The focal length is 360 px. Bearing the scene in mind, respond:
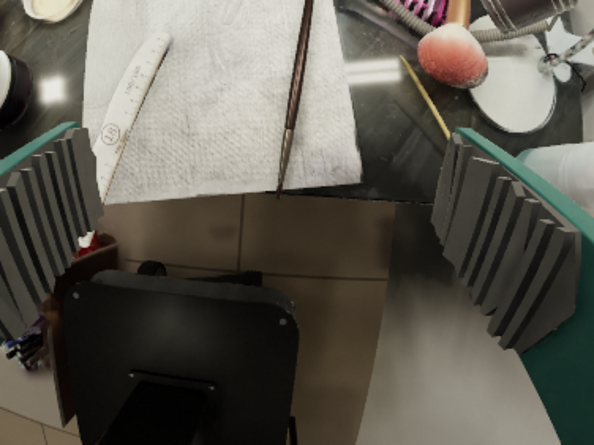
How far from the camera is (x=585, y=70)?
26.9 cm

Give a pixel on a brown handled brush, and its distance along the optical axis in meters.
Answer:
(296,73), 0.235 meters

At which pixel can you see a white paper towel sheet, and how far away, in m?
(221, 76), 0.239 m

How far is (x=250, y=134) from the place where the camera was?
0.805 ft

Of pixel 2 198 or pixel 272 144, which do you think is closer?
pixel 2 198

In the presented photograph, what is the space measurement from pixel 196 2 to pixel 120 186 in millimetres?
151

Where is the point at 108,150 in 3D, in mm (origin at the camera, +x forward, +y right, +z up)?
(236, -137, 51)

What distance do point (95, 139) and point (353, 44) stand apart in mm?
206

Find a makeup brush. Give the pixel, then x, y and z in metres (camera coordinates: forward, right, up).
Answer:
(452, 43), at (0.203, 0.104, 0.113)

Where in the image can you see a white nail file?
(109, 133)

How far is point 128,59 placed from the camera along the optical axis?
0.761ft

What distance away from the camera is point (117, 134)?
235mm

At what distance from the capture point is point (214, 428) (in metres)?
0.640

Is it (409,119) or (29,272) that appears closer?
(29,272)

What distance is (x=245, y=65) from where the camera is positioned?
0.786 feet

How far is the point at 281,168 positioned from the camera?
0.794 feet

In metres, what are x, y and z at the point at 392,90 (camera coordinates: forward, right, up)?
(0.251, 0.072, 0.096)

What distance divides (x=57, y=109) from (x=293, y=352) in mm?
556

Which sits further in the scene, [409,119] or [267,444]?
[267,444]

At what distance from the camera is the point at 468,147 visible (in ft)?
0.215

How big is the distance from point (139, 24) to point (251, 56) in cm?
9.3
